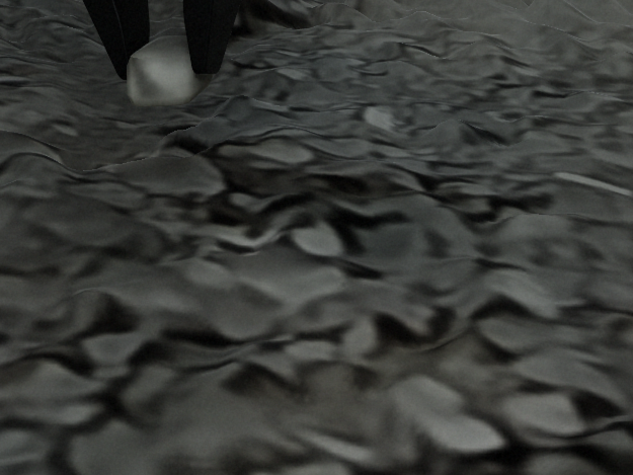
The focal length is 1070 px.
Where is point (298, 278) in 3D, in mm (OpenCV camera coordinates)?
(-5, 12, 310)

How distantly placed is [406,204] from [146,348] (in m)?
0.109

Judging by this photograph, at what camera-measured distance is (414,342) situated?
0.287m

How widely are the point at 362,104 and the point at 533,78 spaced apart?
0.284ft

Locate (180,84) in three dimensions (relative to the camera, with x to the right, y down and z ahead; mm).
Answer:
(-37, -42, 298)

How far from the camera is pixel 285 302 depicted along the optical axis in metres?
0.303

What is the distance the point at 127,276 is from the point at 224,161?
77mm

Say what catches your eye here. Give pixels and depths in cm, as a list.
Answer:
- pale pebble (149, 83): 29.6 cm

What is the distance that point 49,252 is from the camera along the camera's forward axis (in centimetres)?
32.7

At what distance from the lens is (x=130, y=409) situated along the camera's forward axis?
0.257 metres

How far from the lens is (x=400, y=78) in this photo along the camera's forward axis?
0.482 m

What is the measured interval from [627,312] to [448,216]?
69mm

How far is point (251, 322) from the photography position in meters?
0.297

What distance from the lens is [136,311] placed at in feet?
0.973

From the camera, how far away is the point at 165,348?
282 millimetres
